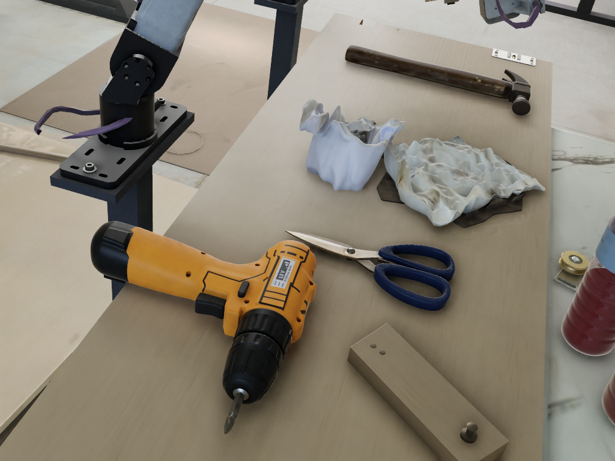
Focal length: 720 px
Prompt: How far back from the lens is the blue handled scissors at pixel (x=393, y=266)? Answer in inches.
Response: 28.7 in

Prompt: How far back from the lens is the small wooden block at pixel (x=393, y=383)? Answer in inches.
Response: 23.6 in

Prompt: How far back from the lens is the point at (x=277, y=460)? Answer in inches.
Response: 21.5 in

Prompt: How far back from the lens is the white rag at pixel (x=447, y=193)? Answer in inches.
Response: 33.2 in

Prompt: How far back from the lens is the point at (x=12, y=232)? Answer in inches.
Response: 70.8 in

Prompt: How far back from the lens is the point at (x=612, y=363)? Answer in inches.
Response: 27.6 in

